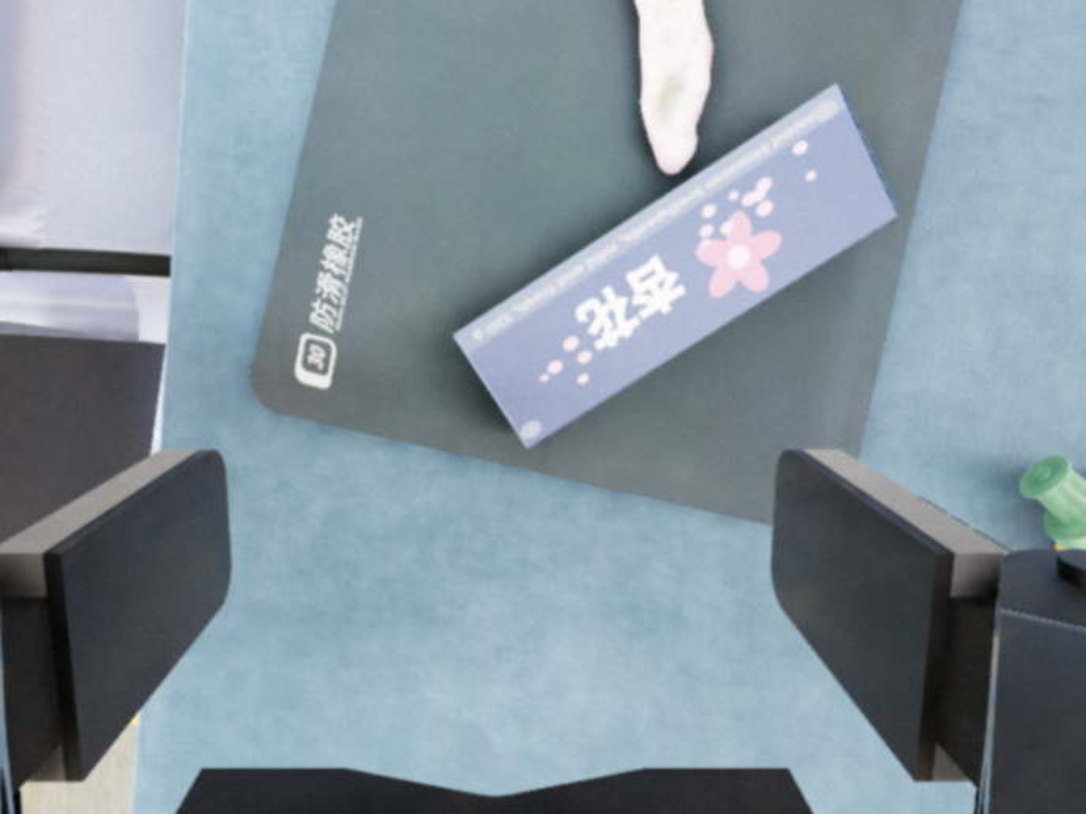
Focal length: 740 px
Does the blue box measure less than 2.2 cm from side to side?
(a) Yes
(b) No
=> (b) No
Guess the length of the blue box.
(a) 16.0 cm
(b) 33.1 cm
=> (a) 16.0 cm
